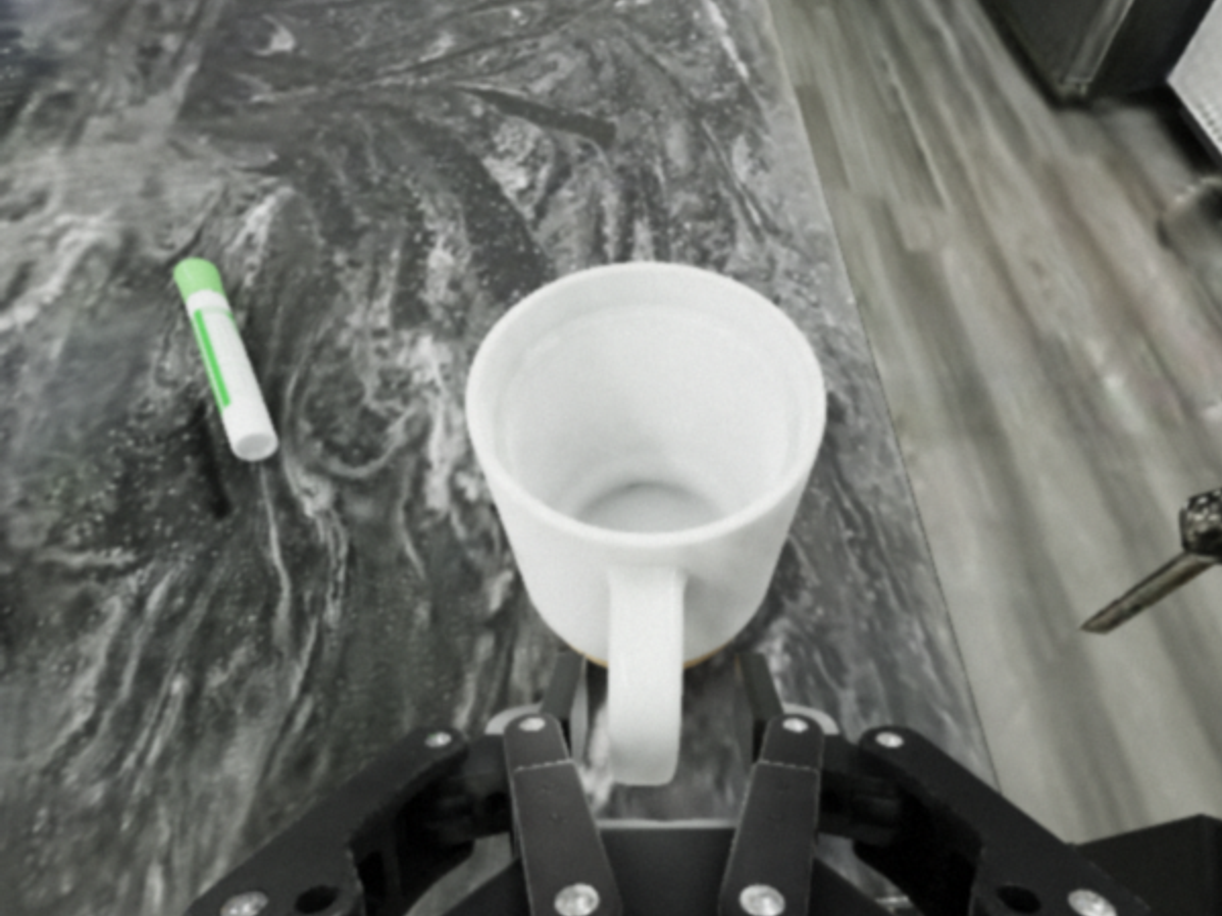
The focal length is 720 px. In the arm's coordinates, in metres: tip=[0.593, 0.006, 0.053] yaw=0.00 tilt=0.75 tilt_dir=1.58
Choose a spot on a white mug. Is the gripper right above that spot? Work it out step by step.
White mug: at (598, 498)
Spot straight below the gripper: (660, 693)
Gap right in the picture ≈ -0.023 m
Gap up in the picture ≈ 0.082 m
Picture right, in the arm's axes = (cos(yaw), sin(yaw)) = (cos(0.00), sin(0.00)) = (1.000, 0.000)
Picture up, in the arm's axes = (-sin(yaw), cos(yaw)) = (0.000, 1.000)
Move = gap right × picture right + gap up × picture up = -0.023 × (1.000, 0.000) + 0.082 × (0.000, 1.000) = (-0.023, 0.082) m
New position = tip + move = (0.593, 0.006) + (-0.023, 0.082) = (0.570, 0.088) m
Distance to move = √((-0.023)² + 0.082²) = 0.085 m
Lined up (within 0.02 m)? 0.085 ≥ 0.02, so no
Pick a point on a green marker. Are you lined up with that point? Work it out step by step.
Green marker: at (229, 349)
Spot straight below the gripper: (660, 693)
Gap right in the picture ≈ -0.186 m
Gap up in the picture ≈ 0.159 m
Picture right, in the arm's axes = (cos(yaw), sin(yaw)) = (cos(0.00), sin(0.00)) = (1.000, 0.000)
Picture up, in the arm's axes = (-sin(yaw), cos(yaw)) = (0.000, 1.000)
Move = gap right × picture right + gap up × picture up = -0.186 × (1.000, 0.000) + 0.159 × (0.000, 1.000) = (-0.186, 0.159) m
New position = tip + move = (0.593, 0.006) + (-0.186, 0.159) = (0.407, 0.165) m
Distance to move = √((-0.186)² + 0.159²) = 0.245 m
Lined up (within 0.02 m)? 0.245 ≥ 0.02, so no
